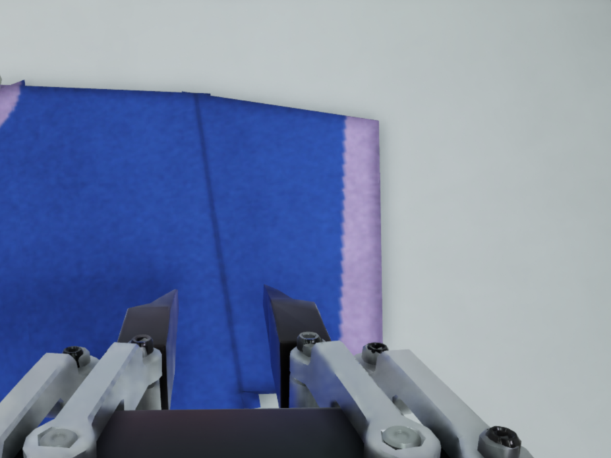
I need the offset from my fingertips to pixel <603, 178> along my own left/right, up/down and forward/back axes. I need it in m.

0.155 metres to the right, 0.029 metres up, 0.055 metres forward.

how far to strafe and how far to raise or lower to aim at pixel <572, 27>
I need it in m.

0.152 metres to the right, 0.088 metres up.

Move the jaws to point at pixel <591, 193>: how far each way? I need it in m.

0.149 metres to the right, 0.024 metres up.

Would moving the gripper 0.2 metres in its pointing direction leave it still before pixel <572, 27>? Reply YES or NO.

NO.

if the hand moves 0.03 metres straight ahead, does it still fall short of pixel <591, 193>
Reply YES or NO.

YES.

